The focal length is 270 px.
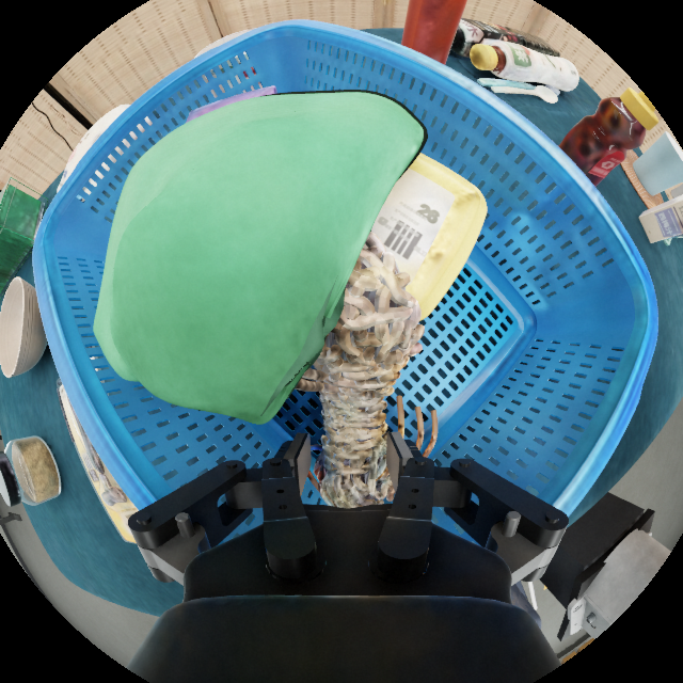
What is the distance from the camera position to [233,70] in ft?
0.386

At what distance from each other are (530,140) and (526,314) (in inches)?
4.85

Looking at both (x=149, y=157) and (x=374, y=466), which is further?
(x=374, y=466)

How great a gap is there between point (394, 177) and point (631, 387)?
0.145 meters

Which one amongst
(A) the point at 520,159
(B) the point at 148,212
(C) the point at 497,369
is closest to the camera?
(B) the point at 148,212

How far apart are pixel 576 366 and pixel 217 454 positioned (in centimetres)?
20.3

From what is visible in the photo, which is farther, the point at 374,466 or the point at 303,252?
the point at 374,466

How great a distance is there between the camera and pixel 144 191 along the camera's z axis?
2.55 inches

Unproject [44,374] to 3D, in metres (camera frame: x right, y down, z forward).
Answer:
(-0.374, 0.041, 0.188)

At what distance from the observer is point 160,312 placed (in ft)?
0.157

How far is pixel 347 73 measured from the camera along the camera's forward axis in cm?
11.9

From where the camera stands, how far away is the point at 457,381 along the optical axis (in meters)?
0.171

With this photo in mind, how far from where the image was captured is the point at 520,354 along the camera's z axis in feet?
0.531

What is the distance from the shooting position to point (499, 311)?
0.177 meters

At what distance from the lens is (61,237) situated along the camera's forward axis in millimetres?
107

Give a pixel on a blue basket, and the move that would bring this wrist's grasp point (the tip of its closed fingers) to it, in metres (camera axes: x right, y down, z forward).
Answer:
(615, 296), offset (0.155, -0.089, -0.047)

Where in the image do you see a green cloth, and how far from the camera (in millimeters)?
(258, 282), 58 millimeters

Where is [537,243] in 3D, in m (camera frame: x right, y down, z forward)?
(0.119, -0.059, 0.126)

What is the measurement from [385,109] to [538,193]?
0.094m
